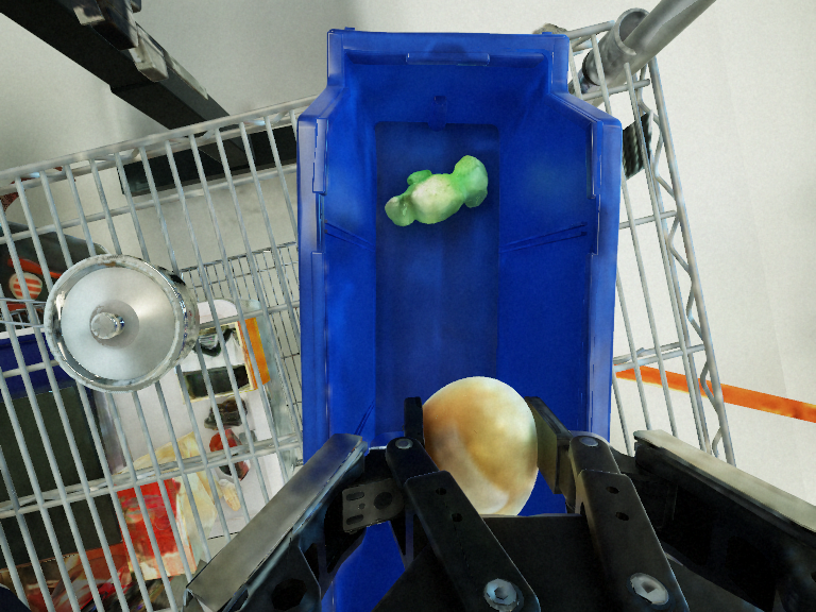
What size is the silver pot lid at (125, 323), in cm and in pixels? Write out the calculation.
True size ≈ 10.0 cm
Edges: (43, 323), (185, 323)
Size in pixels = 185 - 43 = 142 px
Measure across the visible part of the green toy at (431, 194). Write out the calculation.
True size ≈ 7.6 cm
Edges: (385, 210), (487, 177)
Size in pixels = √((487 - 385)² + (210 - 177)²) = 107 px
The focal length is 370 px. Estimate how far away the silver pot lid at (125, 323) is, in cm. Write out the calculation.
Depth = focal length · true size / size in pixels = 370 · 10.0 / 142 = 26.1 cm
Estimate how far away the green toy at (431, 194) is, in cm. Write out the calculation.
Depth = focal length · true size / size in pixels = 370 · 7.6 / 107 = 26.3 cm
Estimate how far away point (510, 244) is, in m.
0.264
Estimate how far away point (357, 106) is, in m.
0.240
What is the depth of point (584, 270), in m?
0.166
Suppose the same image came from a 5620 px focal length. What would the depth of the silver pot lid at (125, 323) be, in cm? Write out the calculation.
Depth = focal length · true size / size in pixels = 5620 · 10.0 / 142 = 395.8 cm
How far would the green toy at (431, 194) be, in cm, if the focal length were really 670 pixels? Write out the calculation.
Depth = focal length · true size / size in pixels = 670 · 7.6 / 107 = 47.6 cm
